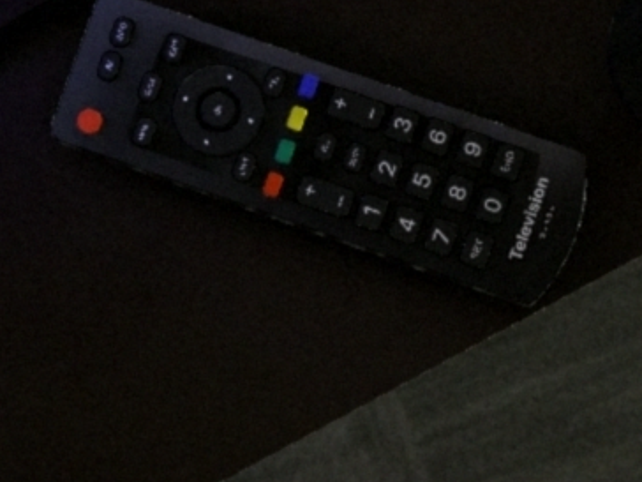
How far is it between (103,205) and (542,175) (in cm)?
13.9

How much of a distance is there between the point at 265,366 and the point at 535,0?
0.144 meters

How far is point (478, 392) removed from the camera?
4.189 feet

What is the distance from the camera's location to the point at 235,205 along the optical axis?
0.493 metres

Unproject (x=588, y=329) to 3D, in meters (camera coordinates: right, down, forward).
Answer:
(0.222, 0.073, 1.279)

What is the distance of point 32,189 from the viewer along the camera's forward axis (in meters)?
0.496

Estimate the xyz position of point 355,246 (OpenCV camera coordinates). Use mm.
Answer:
(10, 2, 472)

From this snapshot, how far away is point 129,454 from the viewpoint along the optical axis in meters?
0.486

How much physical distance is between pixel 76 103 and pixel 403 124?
0.099 m

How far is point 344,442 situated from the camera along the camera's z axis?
127.7cm

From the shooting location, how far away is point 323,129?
47.0 centimetres

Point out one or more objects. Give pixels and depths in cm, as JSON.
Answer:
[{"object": "remote control", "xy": [367, 193], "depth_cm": 46.7}]

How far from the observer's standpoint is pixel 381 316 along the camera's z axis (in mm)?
487

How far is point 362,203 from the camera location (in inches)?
18.34

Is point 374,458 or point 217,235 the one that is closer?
point 217,235

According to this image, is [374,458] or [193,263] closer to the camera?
[193,263]

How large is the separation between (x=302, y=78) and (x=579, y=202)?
9.2 centimetres
